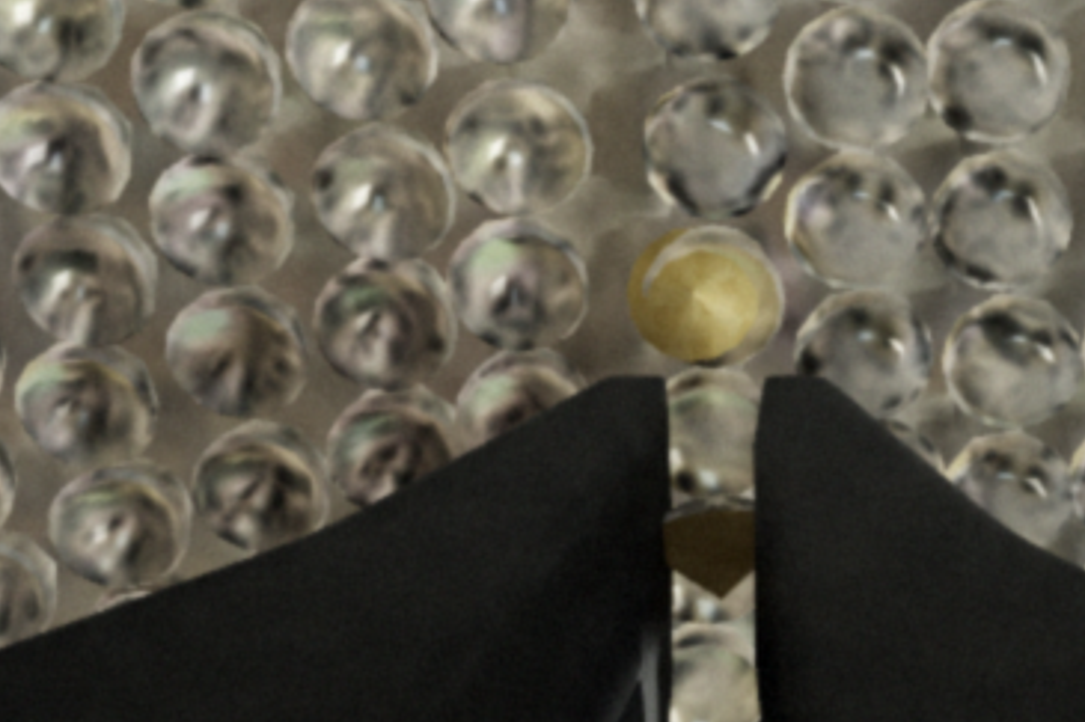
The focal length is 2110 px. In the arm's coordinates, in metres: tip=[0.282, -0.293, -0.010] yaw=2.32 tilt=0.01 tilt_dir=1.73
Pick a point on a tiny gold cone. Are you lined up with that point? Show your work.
Tiny gold cone: pixel (708, 289)
Going straight down, the gripper lands at: (724, 414)
Error right in the image ≈ -0.001 m
Error up in the image ≈ 0.008 m
Image right, in the arm's axes = (cos(yaw), sin(yaw)) = (cos(2.32), sin(2.32)) = (-0.681, 0.732)
Image up, in the arm's axes = (-sin(yaw), cos(yaw)) = (-0.732, -0.681)
Move = error right × image right + error up × image up = -0.001 × (-0.681, 0.732) + 0.008 × (-0.732, -0.681) = (-0.005, -0.006) m
Target = tip + move = (0.282, -0.293) + (-0.005, -0.006) = (0.277, -0.299) m
Length of the move = √((-0.005)² + (-0.006)²) = 0.008 m
Lined up (within 0.02 m)? 0.008 < 0.02, so yes
